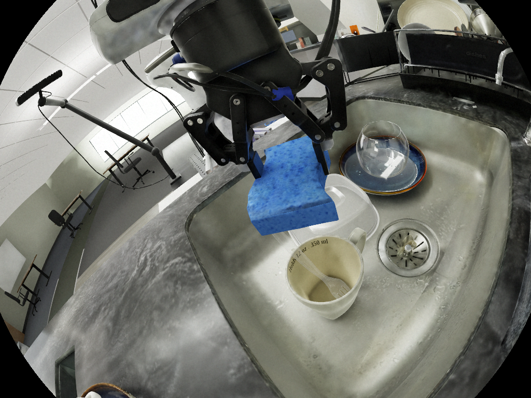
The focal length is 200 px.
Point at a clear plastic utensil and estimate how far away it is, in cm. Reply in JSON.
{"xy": [283, 240], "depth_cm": 23.4}
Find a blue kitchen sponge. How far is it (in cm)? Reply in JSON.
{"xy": [285, 184], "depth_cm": 17.4}
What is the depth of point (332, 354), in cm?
20.8
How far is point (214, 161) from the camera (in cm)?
62.7
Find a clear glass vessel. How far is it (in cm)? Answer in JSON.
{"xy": [377, 159], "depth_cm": 34.2}
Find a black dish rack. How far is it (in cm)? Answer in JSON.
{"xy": [433, 69], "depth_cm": 41.7}
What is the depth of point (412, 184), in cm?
33.0
